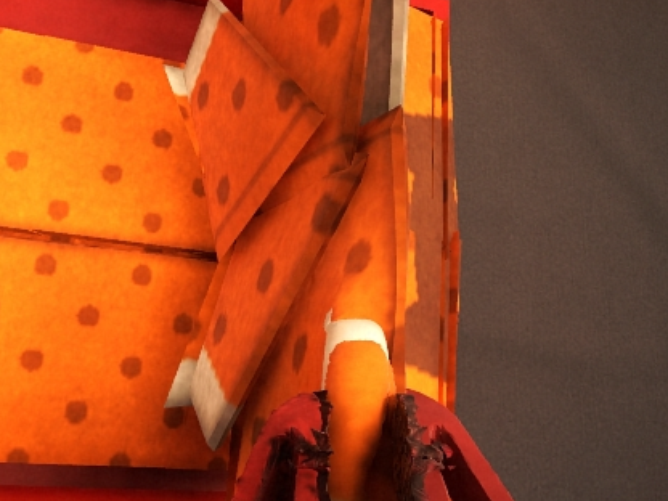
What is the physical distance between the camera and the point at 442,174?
0.220 metres

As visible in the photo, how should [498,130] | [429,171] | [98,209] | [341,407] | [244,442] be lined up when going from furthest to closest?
1. [498,130]
2. [98,209]
3. [429,171]
4. [244,442]
5. [341,407]

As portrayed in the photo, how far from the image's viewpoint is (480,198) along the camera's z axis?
32.0 centimetres

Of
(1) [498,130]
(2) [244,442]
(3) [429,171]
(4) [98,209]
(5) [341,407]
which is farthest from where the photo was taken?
(1) [498,130]

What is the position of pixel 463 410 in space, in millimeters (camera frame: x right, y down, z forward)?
(59, 74, 295)

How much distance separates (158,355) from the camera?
0.242 metres

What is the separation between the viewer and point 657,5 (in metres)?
0.383

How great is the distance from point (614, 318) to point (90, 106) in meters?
0.271

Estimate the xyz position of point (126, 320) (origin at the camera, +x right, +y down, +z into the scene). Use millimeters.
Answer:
(-81, 27, 241)

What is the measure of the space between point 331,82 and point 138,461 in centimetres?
16.9

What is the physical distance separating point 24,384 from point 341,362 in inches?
6.95

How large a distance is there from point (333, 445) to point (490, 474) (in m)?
0.022

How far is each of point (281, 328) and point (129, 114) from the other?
15.4 cm

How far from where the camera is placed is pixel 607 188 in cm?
34.6

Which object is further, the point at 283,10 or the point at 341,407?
the point at 283,10

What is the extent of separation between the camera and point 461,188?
1.040 feet

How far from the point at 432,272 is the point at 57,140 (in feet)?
0.509

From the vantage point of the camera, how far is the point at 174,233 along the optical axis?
0.253 metres

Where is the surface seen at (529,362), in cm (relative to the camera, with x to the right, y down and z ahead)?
(9.4, 5.4, 31.1)

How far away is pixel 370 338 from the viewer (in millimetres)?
101

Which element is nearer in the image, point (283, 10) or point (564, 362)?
point (283, 10)

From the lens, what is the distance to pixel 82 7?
0.267m
